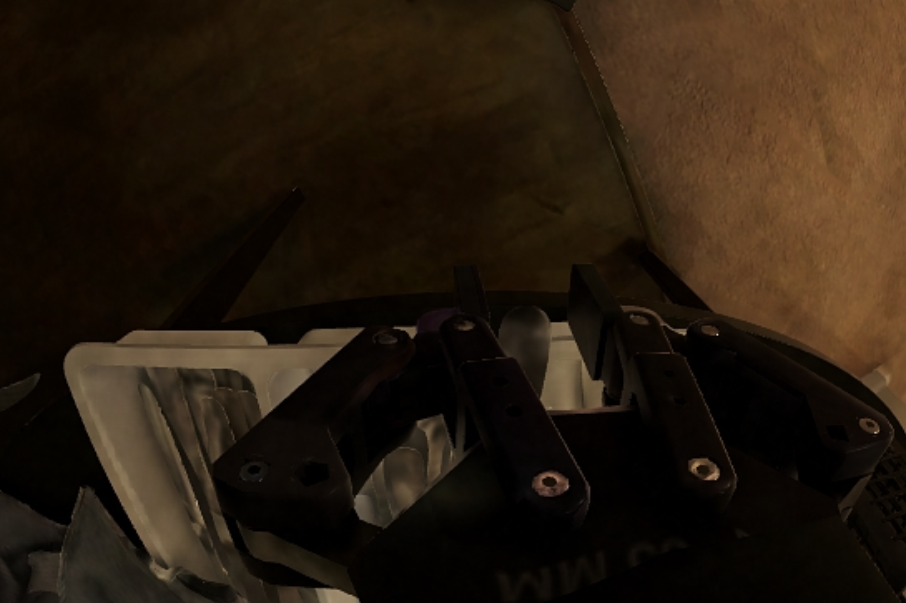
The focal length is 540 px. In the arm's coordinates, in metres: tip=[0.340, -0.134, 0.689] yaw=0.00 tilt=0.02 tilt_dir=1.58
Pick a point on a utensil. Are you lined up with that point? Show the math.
Utensil: at (182, 482)
Where the gripper would land: (447, 103)
Error right in the picture ≈ -0.172 m
Error up in the picture ≈ -0.137 m
Picture right, in the arm's axes = (cos(yaw), sin(yaw)) = (cos(0.00), sin(0.00)) = (1.000, 0.000)
Picture up, in the arm's axes = (-sin(yaw), cos(yaw)) = (0.000, 1.000)
Move = error right * picture right + error up * picture up = -0.172 * (1.000, 0.000) + (-0.137) * (0.000, 1.000) = (-0.172, -0.137) m
Target = tip + move = (0.340, -0.134) + (-0.172, -0.137) = (0.168, -0.271) m
Length of the move = sqrt((-0.172)^2 + (-0.137)^2) = 0.220 m
Lined up (within 0.02 m)? 0.220 >= 0.02, so no
